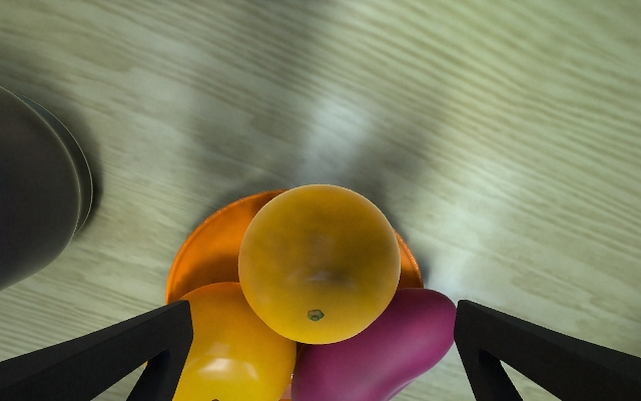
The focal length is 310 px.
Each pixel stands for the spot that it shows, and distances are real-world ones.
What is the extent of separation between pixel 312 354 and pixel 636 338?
0.23 metres

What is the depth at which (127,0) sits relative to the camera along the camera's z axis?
0.15 m

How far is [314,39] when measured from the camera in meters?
0.16

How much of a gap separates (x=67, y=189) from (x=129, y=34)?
82 millimetres

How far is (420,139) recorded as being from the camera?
6.74 inches

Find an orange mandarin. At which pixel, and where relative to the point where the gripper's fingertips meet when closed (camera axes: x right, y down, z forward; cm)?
(291, 264), offset (-1.2, -1.3, 1.7)

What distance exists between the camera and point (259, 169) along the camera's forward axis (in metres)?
0.17

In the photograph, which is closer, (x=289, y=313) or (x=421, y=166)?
(x=289, y=313)

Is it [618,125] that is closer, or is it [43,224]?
[43,224]

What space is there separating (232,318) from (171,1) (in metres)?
0.16

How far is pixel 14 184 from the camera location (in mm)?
122

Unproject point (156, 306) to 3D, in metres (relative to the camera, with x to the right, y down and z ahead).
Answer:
(-0.106, 0.068, 0.198)

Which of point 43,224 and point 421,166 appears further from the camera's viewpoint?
point 421,166

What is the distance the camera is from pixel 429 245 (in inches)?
7.46

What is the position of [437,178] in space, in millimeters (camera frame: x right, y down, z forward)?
(68, -12, 178)

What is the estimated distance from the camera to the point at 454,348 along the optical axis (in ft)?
0.69

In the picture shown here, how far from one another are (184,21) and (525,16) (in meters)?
0.17

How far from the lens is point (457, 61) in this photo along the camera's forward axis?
6.30 inches
